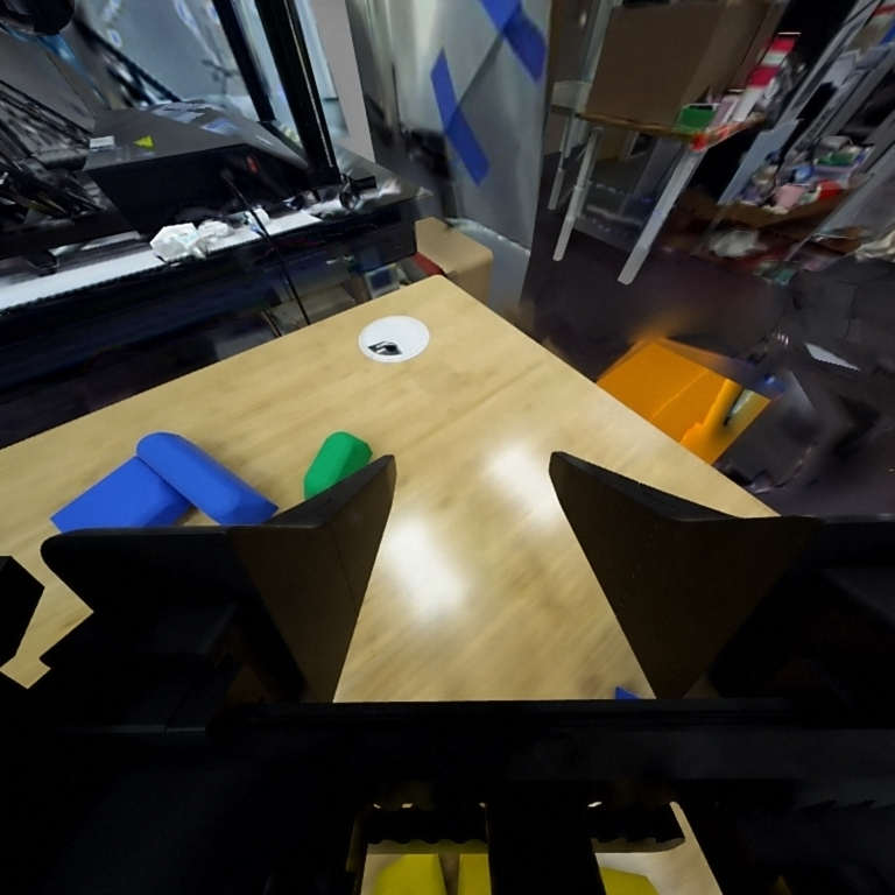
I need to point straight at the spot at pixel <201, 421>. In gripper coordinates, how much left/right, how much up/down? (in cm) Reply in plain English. To line the gripper up with the spot at pixel <201, 421> in its own frame, it should move 27.8 cm left and 4.4 cm down.
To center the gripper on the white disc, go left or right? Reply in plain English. To bring the tool in line with the white disc, nudge it left.
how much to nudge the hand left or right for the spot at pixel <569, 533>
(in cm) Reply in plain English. The side offset from the fingertips to the spot at pixel <569, 533> works out to 9.2 cm right.
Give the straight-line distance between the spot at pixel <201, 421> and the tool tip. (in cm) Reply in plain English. Right now, the spot at pixel <201, 421> is 32.9 cm from the gripper tips.
